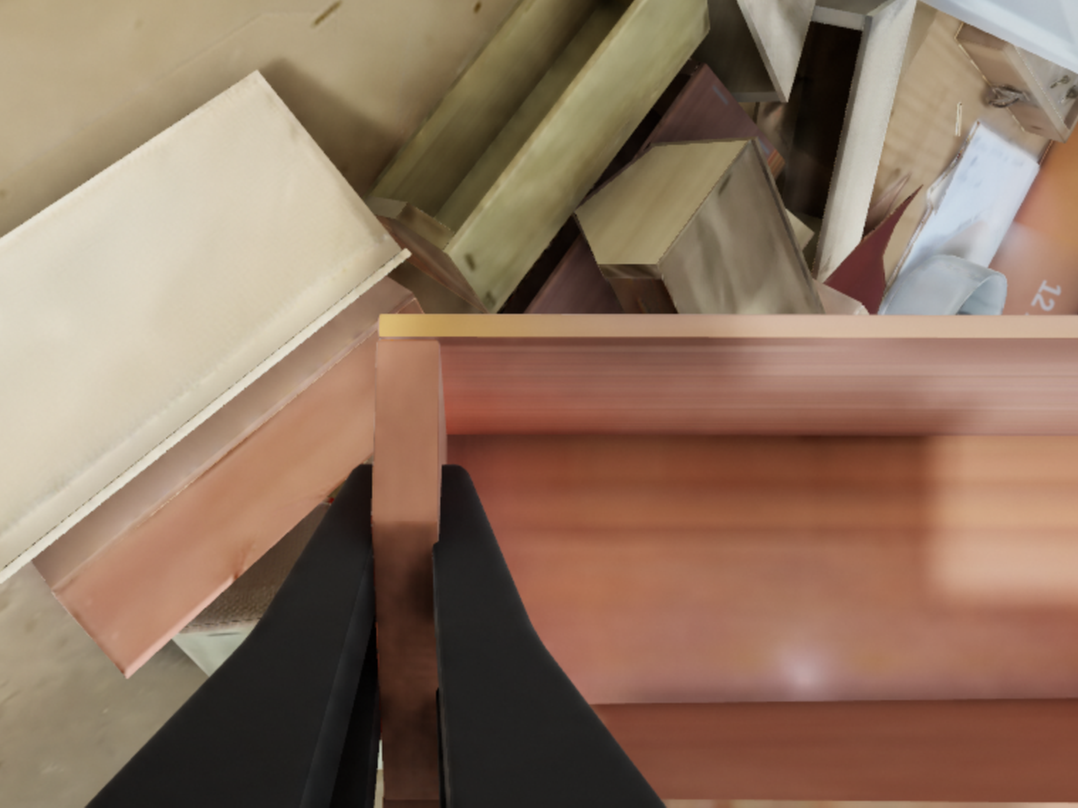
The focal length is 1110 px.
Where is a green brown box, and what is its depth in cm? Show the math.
Location: (431, 198)
Edge pixels: (486, 42), (622, 146)
Span in the image = sqrt((622 - 486)**2 + (146 - 42)**2) = 171 px
Physical span ~ 5.5 cm
Distance = focal length * physical span / span in the image = 1110 * 5.5 / 171 = 35.7 cm
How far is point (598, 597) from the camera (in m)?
0.16
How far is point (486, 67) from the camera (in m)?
0.36
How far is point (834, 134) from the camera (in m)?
0.49
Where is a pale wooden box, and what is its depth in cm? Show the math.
Location: (83, 381)
Edge pixels: (35, 214), (201, 421)
Span in the image = sqrt((201 - 35)**2 + (421 - 214)**2) = 265 px
Physical span ~ 6.2 cm
Distance = focal length * physical span / span in the image = 1110 * 6.2 / 265 = 26.0 cm
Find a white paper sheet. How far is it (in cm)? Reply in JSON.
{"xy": [986, 175], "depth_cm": 70.1}
